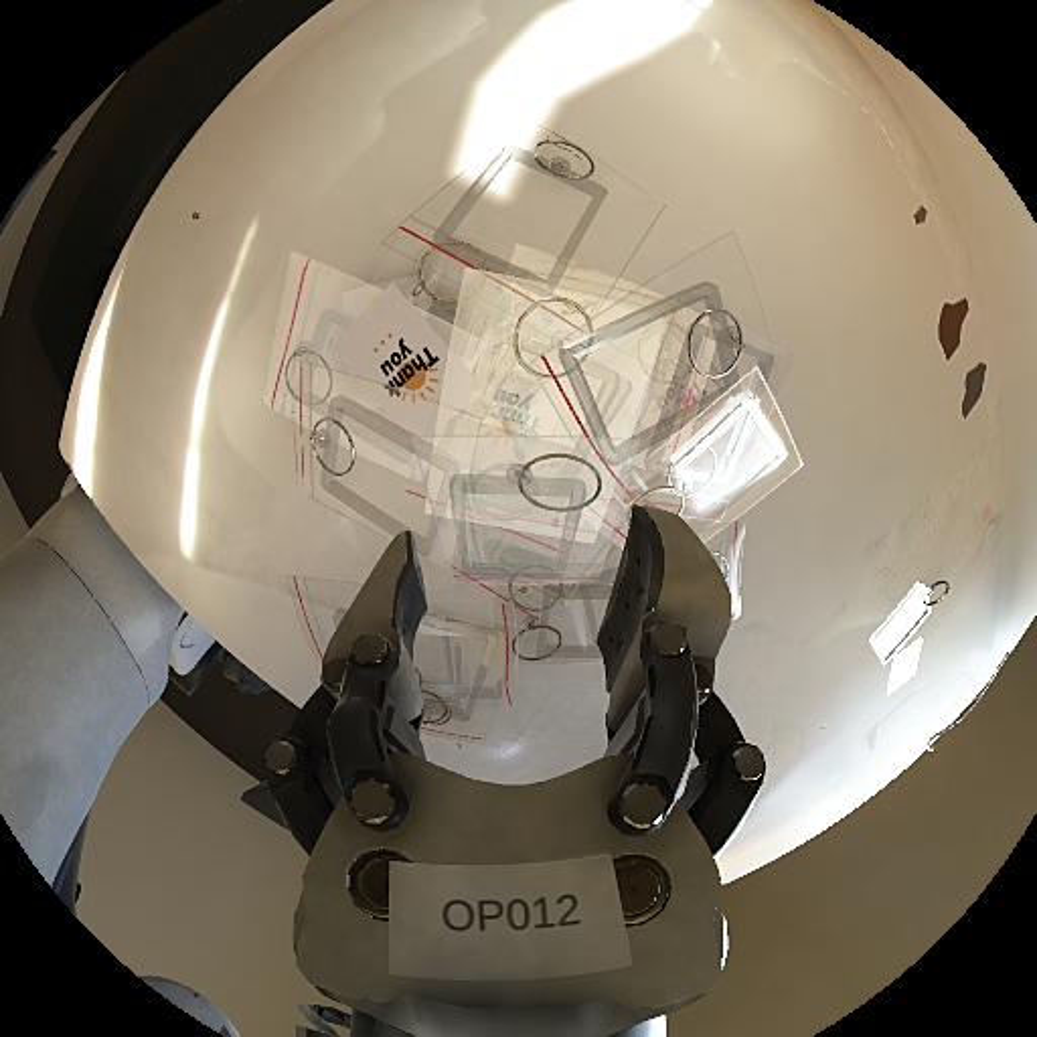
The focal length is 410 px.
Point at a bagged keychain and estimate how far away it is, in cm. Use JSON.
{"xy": [519, 507], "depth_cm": 13.7}
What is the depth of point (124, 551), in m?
0.244
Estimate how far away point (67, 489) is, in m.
0.255
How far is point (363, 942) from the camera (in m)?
0.036
